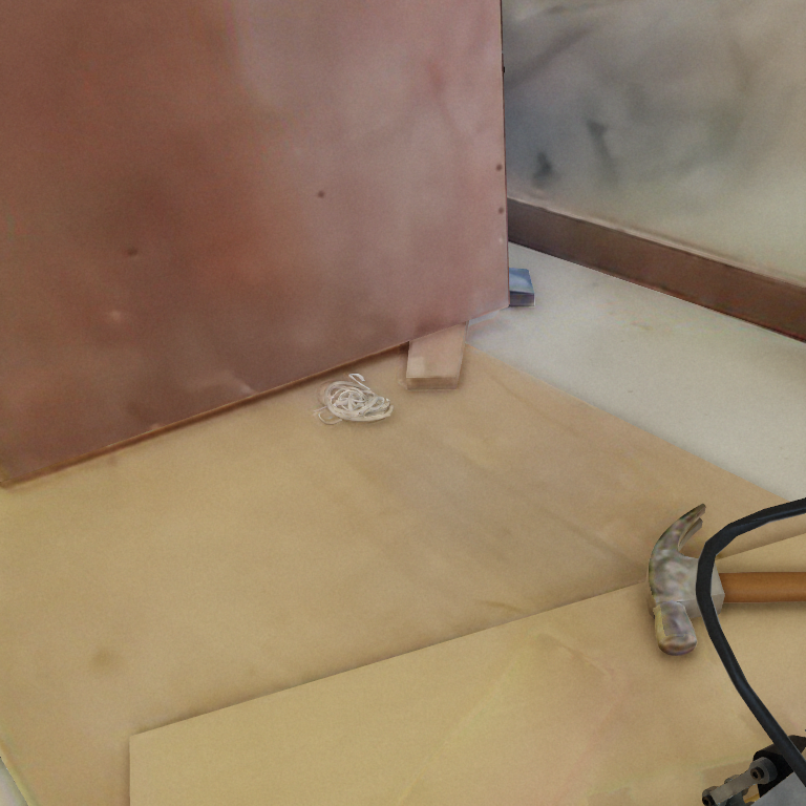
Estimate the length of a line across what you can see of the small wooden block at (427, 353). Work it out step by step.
Physical size ≈ 6.2 cm
Opposite edges: (408, 351), (462, 357)
Size in pixels = √((462 − 408)² + (357 − 351)²) = 54 px
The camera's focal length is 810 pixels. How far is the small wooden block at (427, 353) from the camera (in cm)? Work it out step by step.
Depth = focal length × physical size ÷ size in pixels = 810 × 6.2 ÷ 54 = 93.0 cm
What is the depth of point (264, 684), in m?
0.638
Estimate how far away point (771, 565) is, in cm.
65.1
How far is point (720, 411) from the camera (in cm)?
84.0
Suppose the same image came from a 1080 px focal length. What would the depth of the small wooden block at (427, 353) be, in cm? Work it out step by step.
Depth = focal length × physical size ÷ size in pixels = 1080 × 6.2 ÷ 54 = 124.0 cm
